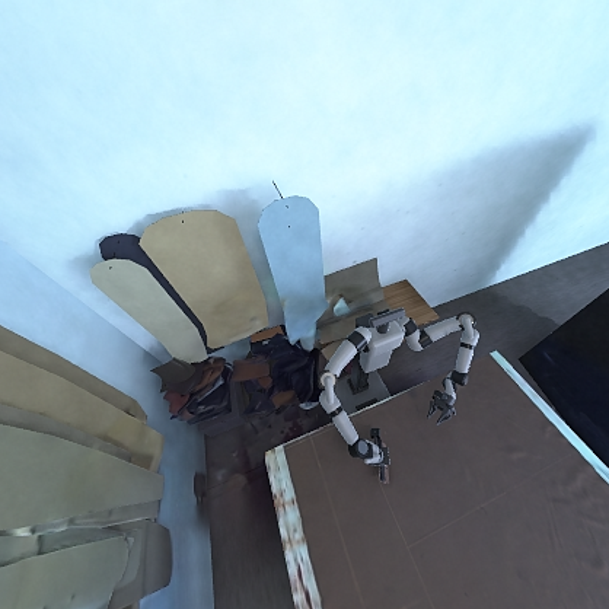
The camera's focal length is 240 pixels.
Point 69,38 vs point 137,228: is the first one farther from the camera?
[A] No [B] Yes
[A]
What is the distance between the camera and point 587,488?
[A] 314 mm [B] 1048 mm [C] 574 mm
[B]
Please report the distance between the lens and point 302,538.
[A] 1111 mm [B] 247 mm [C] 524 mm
[A]
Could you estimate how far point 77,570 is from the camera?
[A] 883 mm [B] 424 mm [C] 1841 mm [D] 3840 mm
[A]
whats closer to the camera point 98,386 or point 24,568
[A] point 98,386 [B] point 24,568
[B]
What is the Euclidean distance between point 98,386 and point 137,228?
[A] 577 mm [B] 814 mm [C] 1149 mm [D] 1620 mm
[B]
